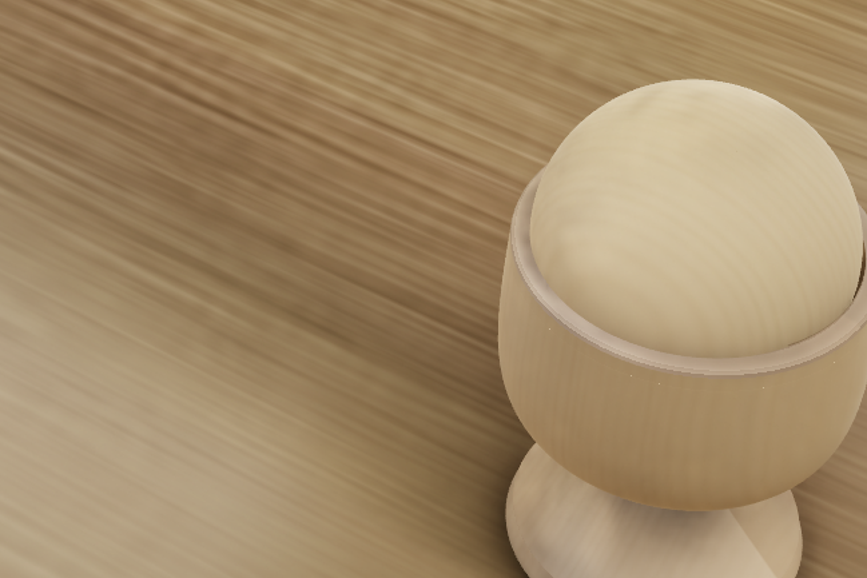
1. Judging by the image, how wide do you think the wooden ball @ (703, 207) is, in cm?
~4.0 centimeters
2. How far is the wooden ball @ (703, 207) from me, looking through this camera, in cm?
~28.5 centimeters
